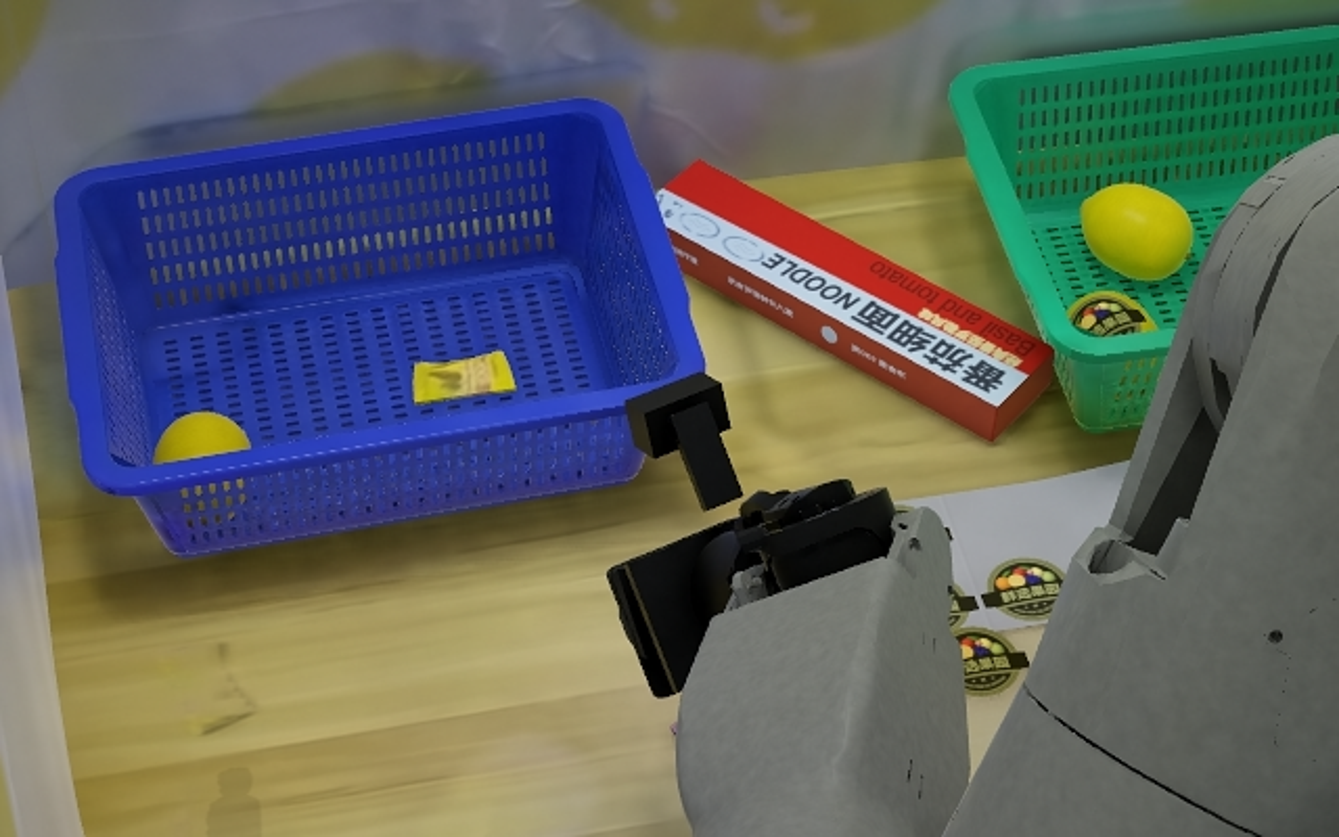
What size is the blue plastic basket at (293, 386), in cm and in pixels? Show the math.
Real size ≈ 35.1 cm
Edge pixels: (67, 375), (679, 271)
Size in the image = √((679 − 67)² + (375 − 271)²) = 621 px
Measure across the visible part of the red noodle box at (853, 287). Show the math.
Real size ≈ 7.2 cm
Edge pixels: (820, 349), (873, 251)
Size in the image = √((873 − 820)² + (349 − 251)²) = 111 px
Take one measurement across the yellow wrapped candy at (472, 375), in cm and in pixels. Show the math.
Real size ≈ 6.0 cm
Edge pixels: (412, 384), (510, 370)
Size in the image = √((510 − 412)² + (384 − 370)²) = 99 px
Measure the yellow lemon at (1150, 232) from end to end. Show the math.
Real size ≈ 6.8 cm
Edge pixels: (1082, 232), (1192, 232)
Size in the image = 1192 − 1082 = 110 px
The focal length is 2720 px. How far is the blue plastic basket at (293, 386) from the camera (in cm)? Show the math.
Depth = focal length × real size ÷ size in the image = 2720 × 35.1 ÷ 621 = 153.7 cm
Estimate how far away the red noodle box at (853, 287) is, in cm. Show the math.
Depth = focal length × real size ÷ size in the image = 2720 × 7.2 ÷ 111 = 176.4 cm
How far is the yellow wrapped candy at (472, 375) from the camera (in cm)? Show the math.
Depth = focal length × real size ÷ size in the image = 2720 × 6.0 ÷ 99 = 164.8 cm
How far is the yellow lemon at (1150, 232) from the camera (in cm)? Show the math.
Depth = focal length × real size ÷ size in the image = 2720 × 6.8 ÷ 110 = 168.1 cm
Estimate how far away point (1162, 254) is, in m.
1.692
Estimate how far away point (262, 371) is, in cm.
165.6
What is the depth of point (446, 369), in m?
1.649
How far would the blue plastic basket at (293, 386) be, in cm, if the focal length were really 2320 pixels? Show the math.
Depth = focal length × real size ÷ size in the image = 2320 × 35.1 ÷ 621 = 131.1 cm
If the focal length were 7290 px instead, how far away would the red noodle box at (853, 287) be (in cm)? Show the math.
Depth = focal length × real size ÷ size in the image = 7290 × 7.2 ÷ 111 = 472.9 cm
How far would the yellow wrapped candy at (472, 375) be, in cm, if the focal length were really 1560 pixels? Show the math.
Depth = focal length × real size ÷ size in the image = 1560 × 6.0 ÷ 99 = 94.5 cm
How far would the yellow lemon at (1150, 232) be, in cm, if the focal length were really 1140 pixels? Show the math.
Depth = focal length × real size ÷ size in the image = 1140 × 6.8 ÷ 110 = 70.5 cm
